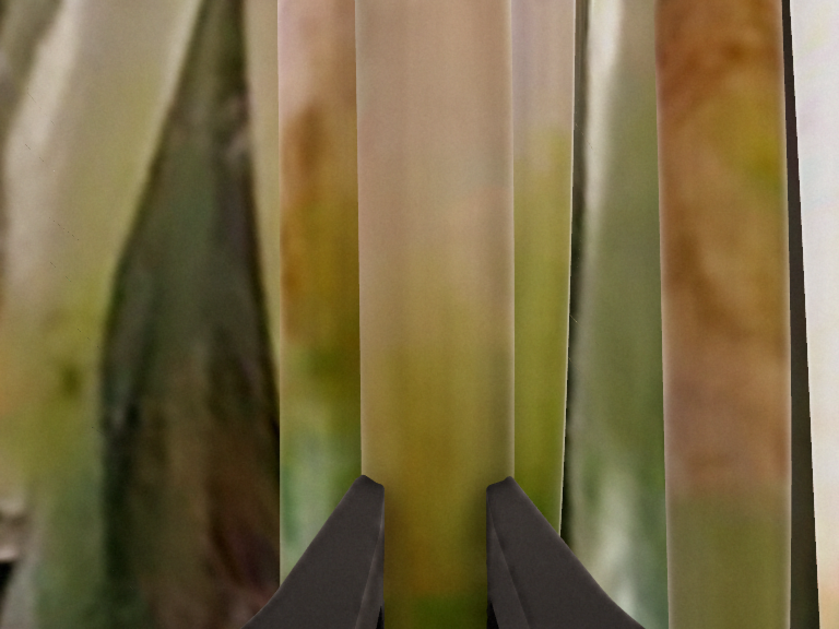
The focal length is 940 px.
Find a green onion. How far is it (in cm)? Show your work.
Position in the image: (723, 527)
Opposite edges: (662, 315), (789, 312)
Span in the image = √((789 - 662)² + (315 - 312)²) = 127 px
Physical span ≈ 1.7 cm
Distance = focal length · physical span / span in the image = 940 · 1.7 / 127 = 12.6 cm
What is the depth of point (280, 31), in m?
0.137
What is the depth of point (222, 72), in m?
0.175
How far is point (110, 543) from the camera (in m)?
0.182
